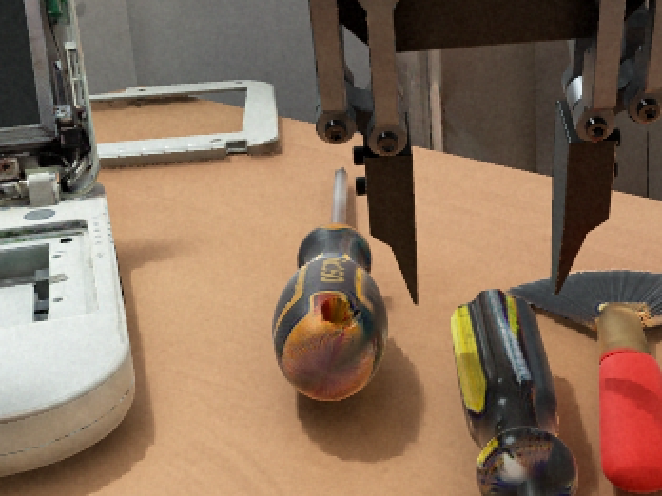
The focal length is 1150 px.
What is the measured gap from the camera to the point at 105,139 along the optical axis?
0.694 metres

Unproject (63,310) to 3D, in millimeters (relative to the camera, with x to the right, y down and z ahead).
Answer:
(-88, 21, 385)

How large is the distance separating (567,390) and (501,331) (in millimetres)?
37

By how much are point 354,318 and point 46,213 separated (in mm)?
177

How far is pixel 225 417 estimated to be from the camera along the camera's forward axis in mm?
345

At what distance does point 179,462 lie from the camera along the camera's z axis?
1.056 ft

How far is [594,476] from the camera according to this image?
0.297 meters

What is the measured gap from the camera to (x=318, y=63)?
265 millimetres

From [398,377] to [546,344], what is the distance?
2.05 inches

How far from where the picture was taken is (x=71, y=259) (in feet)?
1.401

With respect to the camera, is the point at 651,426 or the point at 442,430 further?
the point at 442,430

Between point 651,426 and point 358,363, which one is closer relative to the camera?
point 651,426

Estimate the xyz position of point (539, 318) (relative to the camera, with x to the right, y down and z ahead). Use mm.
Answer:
(72, 24, 395)

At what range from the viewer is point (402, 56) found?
71.5 cm

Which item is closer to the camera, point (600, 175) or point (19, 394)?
point (600, 175)

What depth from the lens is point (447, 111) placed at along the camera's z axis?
708 mm

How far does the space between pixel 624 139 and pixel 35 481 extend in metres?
0.487
